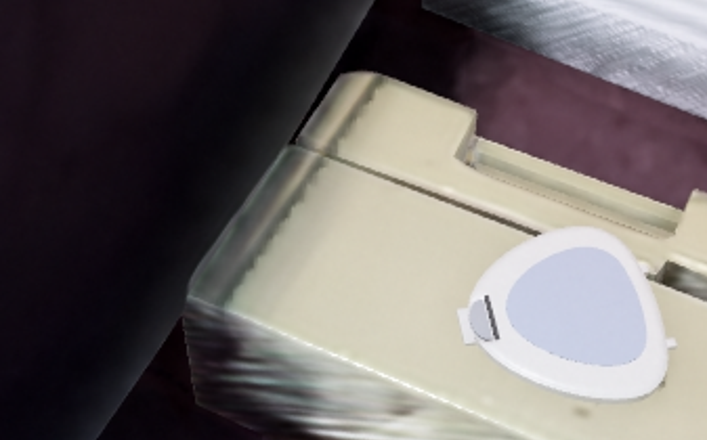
[request] How far is the beige rectangular block at pixel (357, 246) from where the picture was taken, in centimetres?
[reply] approximately 20.8 cm
[request] camera distance: the surface at (110, 38) less than the surface at (359, 250)? Answer yes or no.
[reply] yes
[request] Along the viewing direction, how far away is the white rounded casing at pixel (571, 334), in centimetres?
[reply] approximately 19.2 cm
[request] Depth reading at the surface at (573, 1), in centimetres?
[reply] approximately 24.9 cm
[request] How far is the surface at (307, 49) from me, looking through this camera, in centimetres?
[reply] approximately 20.9 cm
